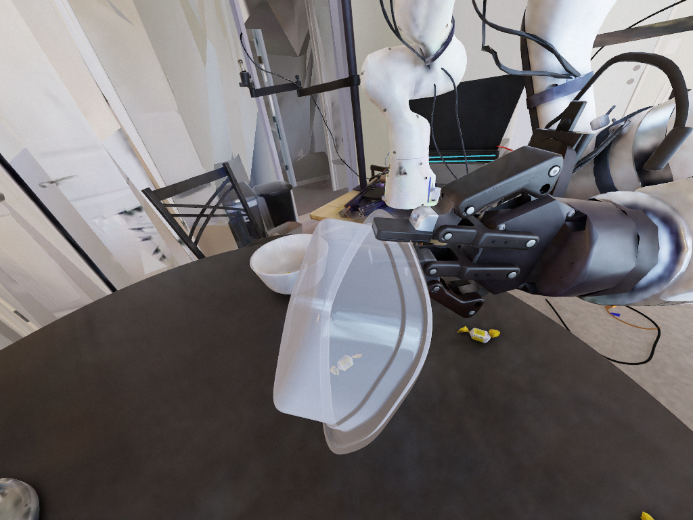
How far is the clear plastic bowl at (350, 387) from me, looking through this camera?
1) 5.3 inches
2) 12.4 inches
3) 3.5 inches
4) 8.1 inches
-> 1
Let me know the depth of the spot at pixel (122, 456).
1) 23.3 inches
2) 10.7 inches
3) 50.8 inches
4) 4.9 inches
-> 2
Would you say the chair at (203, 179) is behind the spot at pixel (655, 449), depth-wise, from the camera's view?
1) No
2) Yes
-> 2
